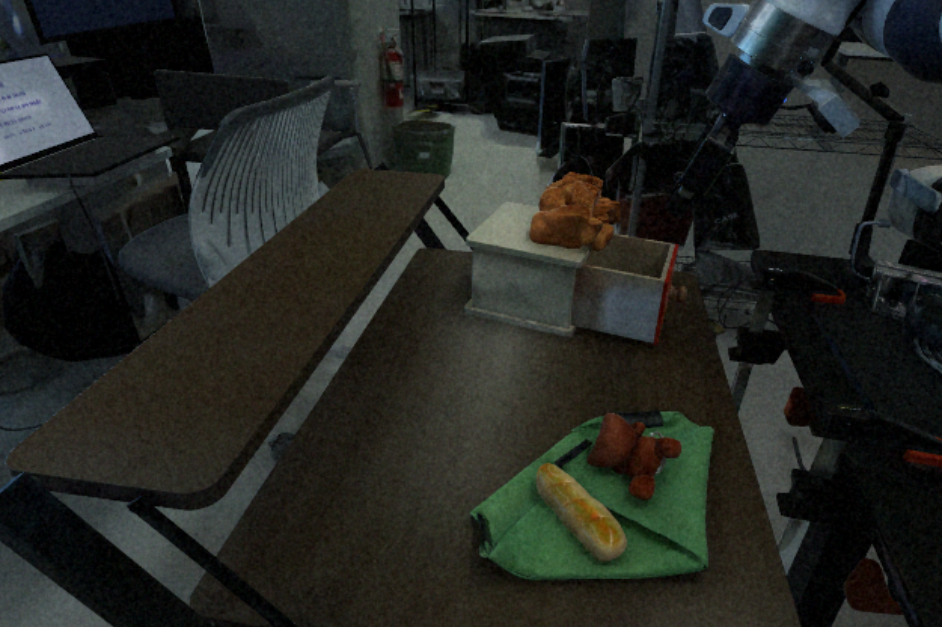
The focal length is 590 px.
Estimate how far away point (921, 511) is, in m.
0.45
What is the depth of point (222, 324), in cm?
51.8
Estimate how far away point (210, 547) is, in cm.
124.7
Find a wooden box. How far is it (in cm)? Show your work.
Position in the image: (523, 282)
Opposite edges: (471, 253), (684, 302)
Size in the image = sqrt((684 - 471)^2 + (302 - 253)^2) = 219 px
Physical size ≈ 27.6 cm
Distance from the camera = focal length * physical size / size in the image = 590 * 27.6 / 219 = 74.4 cm
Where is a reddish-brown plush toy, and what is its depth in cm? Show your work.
Position in the image: (621, 448)
Opposite edges: (597, 439), (661, 471)
Size in the image = sqrt((661 - 597)^2 + (471 - 439)^2) = 72 px
Physical size ≈ 6.2 cm
Distance from the camera = focal length * physical size / size in the image = 590 * 6.2 / 72 = 50.8 cm
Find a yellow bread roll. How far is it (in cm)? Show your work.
Position in the image: (552, 480)
Opposite edges: (539, 467), (620, 554)
Size in the image = sqrt((620 - 539)^2 + (554 - 467)^2) = 119 px
Physical size ≈ 9.7 cm
Distance from the camera = focal length * physical size / size in the image = 590 * 9.7 / 119 = 48.1 cm
